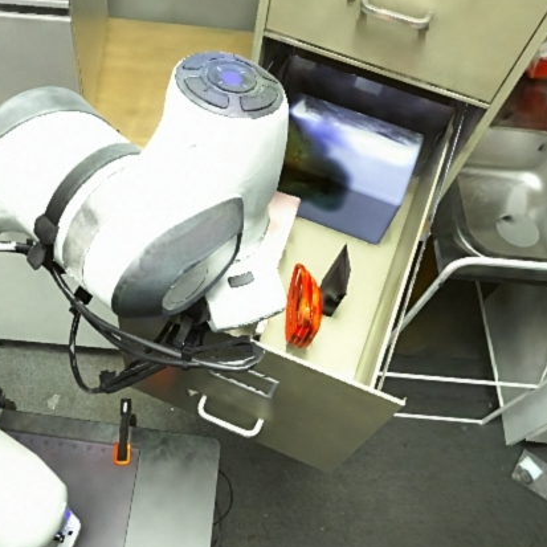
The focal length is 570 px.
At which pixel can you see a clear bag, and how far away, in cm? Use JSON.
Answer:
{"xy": [543, 476], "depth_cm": 202.9}

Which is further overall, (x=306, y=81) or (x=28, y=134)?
(x=306, y=81)

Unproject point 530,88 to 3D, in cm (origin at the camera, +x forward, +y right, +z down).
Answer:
(169.9, 67.2, -48.4)

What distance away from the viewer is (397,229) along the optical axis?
115.2 centimetres

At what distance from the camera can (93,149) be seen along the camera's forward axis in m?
0.355

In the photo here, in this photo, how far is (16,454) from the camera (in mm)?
551

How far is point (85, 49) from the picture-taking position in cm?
123.4

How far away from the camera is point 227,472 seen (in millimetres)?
1832

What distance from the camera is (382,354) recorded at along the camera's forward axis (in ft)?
2.614

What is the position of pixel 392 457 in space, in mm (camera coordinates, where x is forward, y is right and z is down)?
(1969, 400, 634)

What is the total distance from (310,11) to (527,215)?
1.010 metres

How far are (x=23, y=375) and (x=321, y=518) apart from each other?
111.9cm

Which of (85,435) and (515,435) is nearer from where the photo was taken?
(85,435)

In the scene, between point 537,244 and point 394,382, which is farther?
point 394,382

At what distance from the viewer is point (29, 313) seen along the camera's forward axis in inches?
66.15

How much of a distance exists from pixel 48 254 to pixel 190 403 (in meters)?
0.531

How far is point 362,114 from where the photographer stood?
3.691 ft

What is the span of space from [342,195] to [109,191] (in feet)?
2.431
